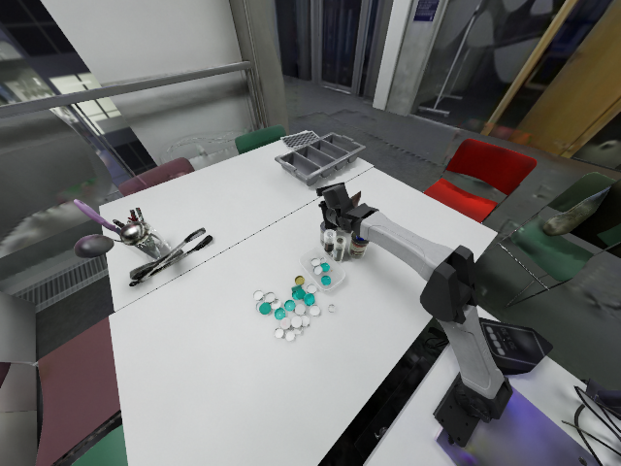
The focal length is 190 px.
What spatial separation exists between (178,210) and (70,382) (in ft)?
2.80

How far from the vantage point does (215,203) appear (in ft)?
3.55

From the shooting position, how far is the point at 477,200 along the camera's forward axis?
1.49 metres

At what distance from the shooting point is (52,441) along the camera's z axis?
27.39 inches

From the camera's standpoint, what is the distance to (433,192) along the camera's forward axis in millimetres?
1529

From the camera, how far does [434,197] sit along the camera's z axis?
1502 mm

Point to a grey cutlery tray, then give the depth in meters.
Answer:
(305, 167), 1.221 meters

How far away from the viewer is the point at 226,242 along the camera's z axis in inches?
35.57

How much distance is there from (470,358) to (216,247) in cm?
93.1

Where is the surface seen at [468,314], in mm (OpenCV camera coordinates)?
(303, 156, 366)

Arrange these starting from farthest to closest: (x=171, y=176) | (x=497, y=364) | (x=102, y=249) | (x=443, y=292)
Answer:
1. (x=171, y=176)
2. (x=102, y=249)
3. (x=497, y=364)
4. (x=443, y=292)

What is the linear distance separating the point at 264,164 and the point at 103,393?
1.36 metres

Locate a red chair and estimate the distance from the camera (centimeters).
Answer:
[506, 171], 136.8 centimeters

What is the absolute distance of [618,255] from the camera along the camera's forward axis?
1.11 metres

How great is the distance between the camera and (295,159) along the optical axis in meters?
1.26

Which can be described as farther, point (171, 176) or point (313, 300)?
point (171, 176)

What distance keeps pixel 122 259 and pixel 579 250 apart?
2480 millimetres

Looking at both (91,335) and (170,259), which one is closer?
(170,259)

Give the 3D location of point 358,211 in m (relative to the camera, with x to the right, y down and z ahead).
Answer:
(0.123, -0.056, 0.486)

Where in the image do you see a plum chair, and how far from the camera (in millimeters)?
(86,388), 793 millimeters
